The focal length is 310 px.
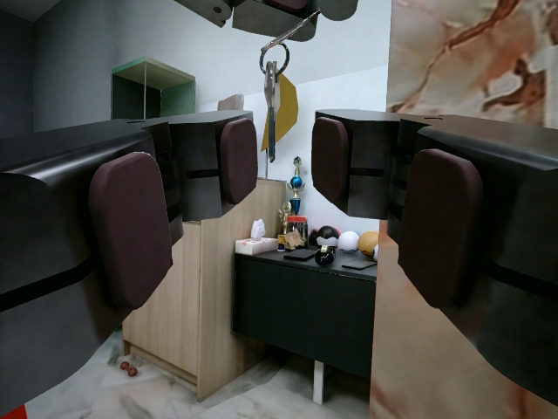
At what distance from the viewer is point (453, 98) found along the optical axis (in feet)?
1.121

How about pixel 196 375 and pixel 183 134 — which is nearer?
pixel 183 134

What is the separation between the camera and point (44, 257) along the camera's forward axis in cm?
4.6

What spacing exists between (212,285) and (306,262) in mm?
396

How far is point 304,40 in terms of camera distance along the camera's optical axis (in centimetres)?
20.5

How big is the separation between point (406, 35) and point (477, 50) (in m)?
0.081

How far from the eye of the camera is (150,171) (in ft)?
0.216

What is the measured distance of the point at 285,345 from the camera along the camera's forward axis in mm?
1228

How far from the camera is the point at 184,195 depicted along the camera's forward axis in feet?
0.345

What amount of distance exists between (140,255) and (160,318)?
4.916 ft

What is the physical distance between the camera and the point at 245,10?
18.6 centimetres

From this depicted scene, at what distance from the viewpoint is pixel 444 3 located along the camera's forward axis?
353 mm

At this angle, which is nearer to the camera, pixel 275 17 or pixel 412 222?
pixel 412 222

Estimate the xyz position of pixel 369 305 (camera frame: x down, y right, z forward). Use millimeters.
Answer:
(319, 299, 1039)

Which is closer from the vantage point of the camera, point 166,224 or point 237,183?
point 166,224

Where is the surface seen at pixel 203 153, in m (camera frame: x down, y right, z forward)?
(-0.018, -0.024, 0.102)

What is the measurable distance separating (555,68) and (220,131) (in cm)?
35.6
